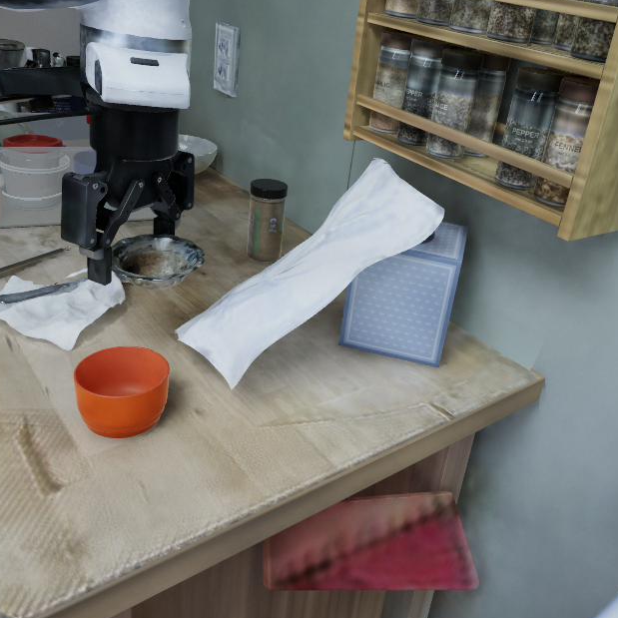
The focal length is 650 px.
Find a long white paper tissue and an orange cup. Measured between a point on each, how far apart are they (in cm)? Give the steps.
Long white paper tissue: pixel (369, 233), depth ≈ 63.4 cm
Orange cup: pixel (115, 405), depth ≈ 51.0 cm
Offset across the image ≈ 24.6 cm
Depth offset = 63.4 − 51.0 = 12.4 cm
Straight-line distance = √(offset across the image² + depth offset²) = √(24.6² + 12.4²) = 27.5 cm
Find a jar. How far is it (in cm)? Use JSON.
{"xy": [261, 251], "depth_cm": 86.7}
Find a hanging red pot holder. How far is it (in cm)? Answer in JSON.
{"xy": [415, 546], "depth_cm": 73.1}
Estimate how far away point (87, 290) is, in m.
0.723
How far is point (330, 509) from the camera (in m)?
0.624
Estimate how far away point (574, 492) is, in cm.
72.1
